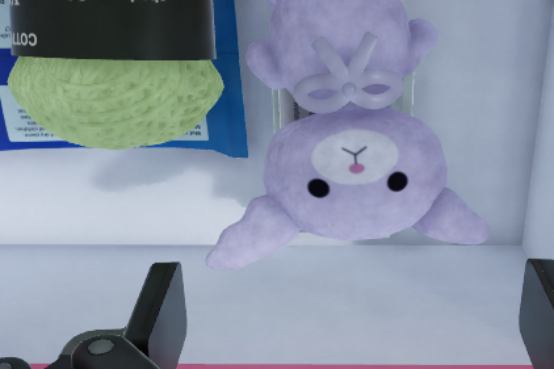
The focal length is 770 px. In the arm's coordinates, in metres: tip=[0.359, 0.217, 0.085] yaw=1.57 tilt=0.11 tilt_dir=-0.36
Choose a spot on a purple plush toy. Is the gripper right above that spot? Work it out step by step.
Purple plush toy: at (343, 75)
Spot straight below the gripper: (357, 134)
Offset right in the picture ≈ -0.006 m
Offset up in the picture ≈ 0.022 m
Picture right, in the arm's axes = (cos(yaw), sin(yaw)) = (cos(1.57), sin(1.57)) = (0.001, 1.000)
Picture up, in the arm's axes = (-sin(yaw), cos(yaw)) = (-1.000, 0.001)
Move = offset right * picture right + offset up * picture up = -0.006 * (0.001, 1.000) + 0.022 * (-1.000, 0.001) = (-0.022, -0.006) m
Target = tip + move = (0.359, 0.217) + (-0.022, -0.006) = (0.337, 0.211) m
Length of the move = sqrt((-0.022)^2 + (-0.006)^2) = 0.023 m
Lined up (within 0.02 m)? 0.023 >= 0.02, so no
